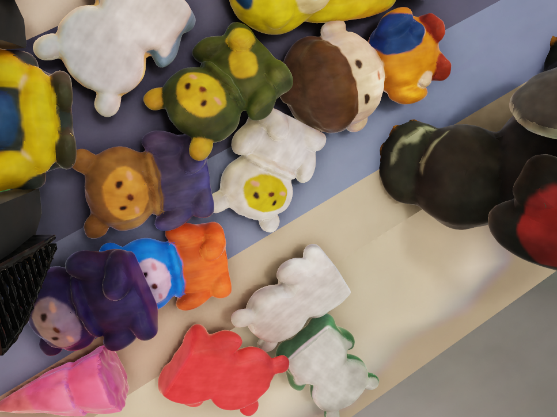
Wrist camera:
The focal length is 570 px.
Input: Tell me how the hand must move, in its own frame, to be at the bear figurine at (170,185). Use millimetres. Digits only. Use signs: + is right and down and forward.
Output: [38, 28, 41]
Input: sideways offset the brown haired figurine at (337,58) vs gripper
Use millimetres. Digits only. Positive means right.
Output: 106
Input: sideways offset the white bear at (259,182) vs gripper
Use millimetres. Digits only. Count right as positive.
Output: 73
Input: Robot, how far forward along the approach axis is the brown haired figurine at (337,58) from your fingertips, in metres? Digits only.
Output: 0.056
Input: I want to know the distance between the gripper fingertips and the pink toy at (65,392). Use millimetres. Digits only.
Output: 110
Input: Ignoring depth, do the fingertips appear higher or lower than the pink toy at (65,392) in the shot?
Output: higher
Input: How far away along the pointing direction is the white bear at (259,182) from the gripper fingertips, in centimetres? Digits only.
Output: 5.7
